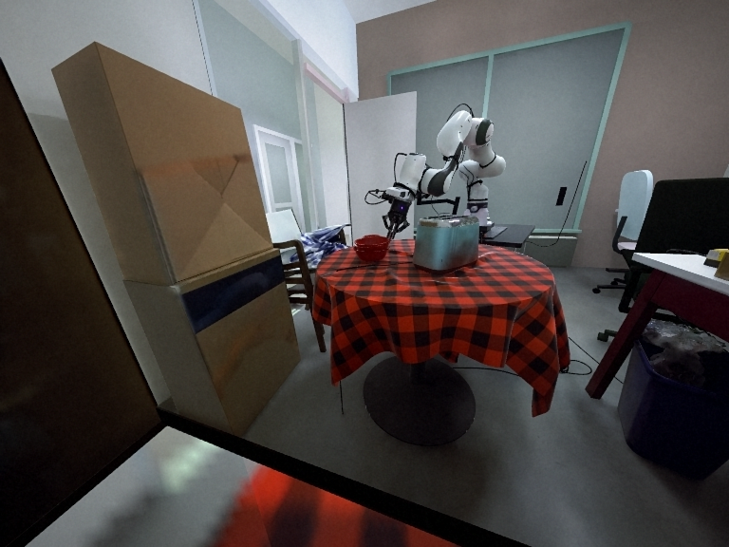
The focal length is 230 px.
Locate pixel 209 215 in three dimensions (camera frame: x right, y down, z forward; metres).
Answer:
(-0.612, -0.230, 0.899)

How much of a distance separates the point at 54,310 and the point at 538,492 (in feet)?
5.996

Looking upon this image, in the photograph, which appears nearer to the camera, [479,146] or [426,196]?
[479,146]

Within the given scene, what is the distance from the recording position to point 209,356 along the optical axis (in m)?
0.887

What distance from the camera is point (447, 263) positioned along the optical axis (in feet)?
2.559

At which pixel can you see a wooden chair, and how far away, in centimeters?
(308,307), 215.9 centimeters

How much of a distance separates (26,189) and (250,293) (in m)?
0.739

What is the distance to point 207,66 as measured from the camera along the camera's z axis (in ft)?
4.029

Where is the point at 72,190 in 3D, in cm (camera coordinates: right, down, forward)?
(-104.6, -29.8, 81.7)

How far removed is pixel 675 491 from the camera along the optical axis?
2.627 feet

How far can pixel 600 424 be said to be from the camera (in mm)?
1032

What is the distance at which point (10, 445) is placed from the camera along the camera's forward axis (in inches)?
28.90

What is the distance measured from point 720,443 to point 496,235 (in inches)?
41.93

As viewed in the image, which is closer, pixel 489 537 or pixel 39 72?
pixel 489 537

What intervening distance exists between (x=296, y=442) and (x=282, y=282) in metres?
0.773

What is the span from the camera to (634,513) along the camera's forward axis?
75.2cm

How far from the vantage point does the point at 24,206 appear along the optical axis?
2.385ft

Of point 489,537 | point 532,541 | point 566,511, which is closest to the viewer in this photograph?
point 489,537

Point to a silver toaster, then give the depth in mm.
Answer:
[450,248], 768 mm
